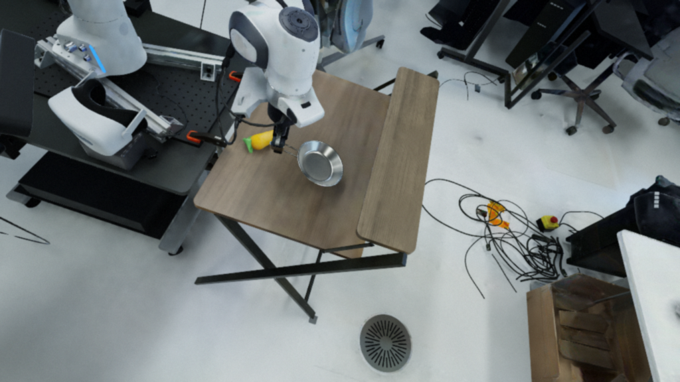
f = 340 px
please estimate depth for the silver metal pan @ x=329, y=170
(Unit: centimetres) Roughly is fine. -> about 95 cm
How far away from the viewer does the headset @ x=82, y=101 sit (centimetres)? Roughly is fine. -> about 75 cm
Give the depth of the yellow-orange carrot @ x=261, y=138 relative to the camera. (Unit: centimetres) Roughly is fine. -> about 95 cm
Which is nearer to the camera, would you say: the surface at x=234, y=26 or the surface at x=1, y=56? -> the surface at x=1, y=56
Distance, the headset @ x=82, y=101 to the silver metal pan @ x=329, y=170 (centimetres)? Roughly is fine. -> about 58 cm
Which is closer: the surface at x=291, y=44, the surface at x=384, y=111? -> the surface at x=291, y=44
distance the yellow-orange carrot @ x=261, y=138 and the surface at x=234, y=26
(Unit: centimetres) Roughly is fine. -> about 37 cm
